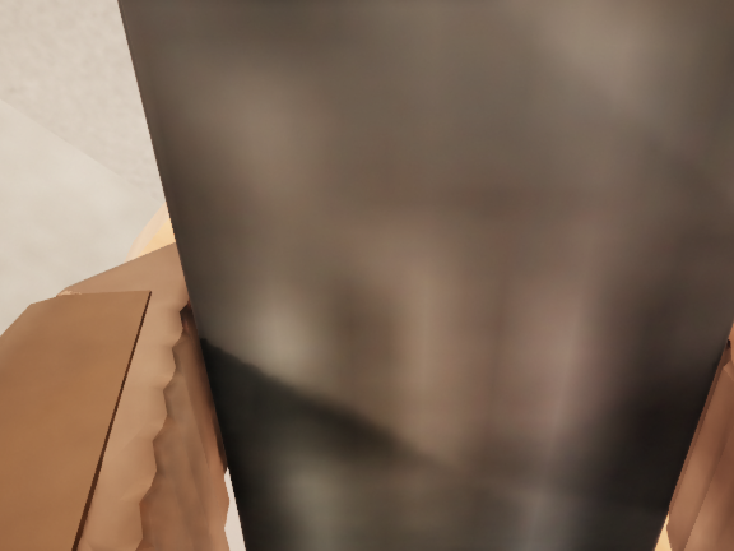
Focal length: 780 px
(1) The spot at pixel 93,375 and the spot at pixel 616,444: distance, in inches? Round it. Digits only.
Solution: 2
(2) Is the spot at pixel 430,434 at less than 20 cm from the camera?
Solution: Yes
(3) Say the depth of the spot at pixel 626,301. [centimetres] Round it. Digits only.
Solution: 7
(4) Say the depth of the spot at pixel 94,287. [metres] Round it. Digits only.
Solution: 0.08
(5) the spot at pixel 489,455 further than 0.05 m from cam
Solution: Yes
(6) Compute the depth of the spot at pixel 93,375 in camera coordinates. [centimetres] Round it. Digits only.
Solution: 6
